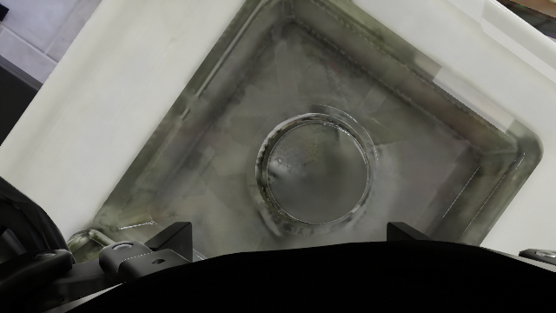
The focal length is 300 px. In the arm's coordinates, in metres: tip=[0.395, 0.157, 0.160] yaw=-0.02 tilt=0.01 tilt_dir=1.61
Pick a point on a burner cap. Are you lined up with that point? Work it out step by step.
Burner cap: pixel (302, 158)
Spot straight below the gripper: (284, 210)
Gap right in the image ≈ 0.010 m
Gap up in the image ≈ 0.036 m
Image right, in the arm's axes = (cos(yaw), sin(yaw)) = (cos(-0.02), sin(-0.02)) = (1.000, -0.020)
Image up, in the arm's axes = (-sin(yaw), cos(yaw)) = (0.020, 1.000)
Move = gap right × image right + gap up × image up = 0.010 × (1.000, -0.020) + 0.036 × (0.020, 1.000) = (0.011, 0.036) m
Target = tip + move = (0.395, 0.157) + (0.011, 0.036) = (0.406, 0.193) m
Distance to move = √(0.011² + 0.036²) = 0.038 m
Lined up (within 0.02 m)? 0.038 ≥ 0.02, so no
